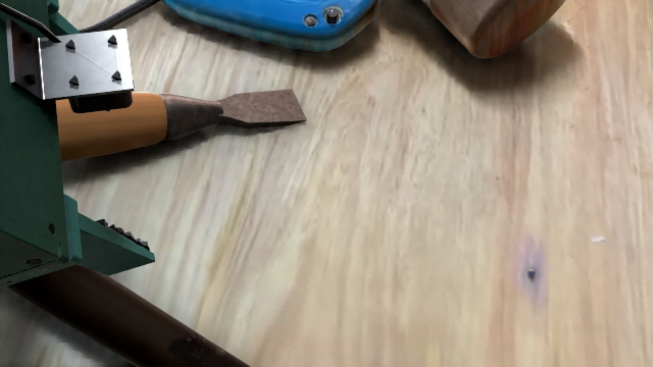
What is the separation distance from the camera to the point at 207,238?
589 mm

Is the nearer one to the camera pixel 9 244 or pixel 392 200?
pixel 9 244

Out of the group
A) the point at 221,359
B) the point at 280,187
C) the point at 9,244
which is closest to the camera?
the point at 9,244

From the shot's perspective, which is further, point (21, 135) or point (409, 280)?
point (409, 280)

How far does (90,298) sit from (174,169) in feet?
0.372

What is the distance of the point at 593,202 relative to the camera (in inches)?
25.27

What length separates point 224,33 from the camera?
2.265 ft

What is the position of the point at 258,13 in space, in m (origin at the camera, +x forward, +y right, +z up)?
(0.667, -0.042, 0.106)

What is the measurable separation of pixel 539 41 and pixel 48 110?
0.408 metres

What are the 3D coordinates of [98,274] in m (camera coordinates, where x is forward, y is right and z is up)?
(0.538, -0.114, -0.046)

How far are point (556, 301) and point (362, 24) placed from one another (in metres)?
0.212

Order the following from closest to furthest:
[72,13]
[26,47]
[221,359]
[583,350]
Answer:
1. [26,47]
2. [221,359]
3. [583,350]
4. [72,13]

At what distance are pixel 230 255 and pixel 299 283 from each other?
0.135 ft

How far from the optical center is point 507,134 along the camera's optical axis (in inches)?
26.28

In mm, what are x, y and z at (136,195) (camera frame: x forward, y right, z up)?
(601, -107, -7)

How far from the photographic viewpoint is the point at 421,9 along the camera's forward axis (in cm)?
72.9

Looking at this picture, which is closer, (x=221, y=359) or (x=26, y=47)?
(x=26, y=47)

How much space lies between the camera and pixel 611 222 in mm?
634

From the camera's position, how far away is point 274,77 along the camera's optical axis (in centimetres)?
67.1

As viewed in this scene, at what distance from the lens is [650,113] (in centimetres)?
69.5

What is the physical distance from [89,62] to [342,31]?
0.277 m

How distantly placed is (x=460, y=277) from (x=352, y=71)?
16.3 centimetres

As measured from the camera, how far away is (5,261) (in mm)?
380
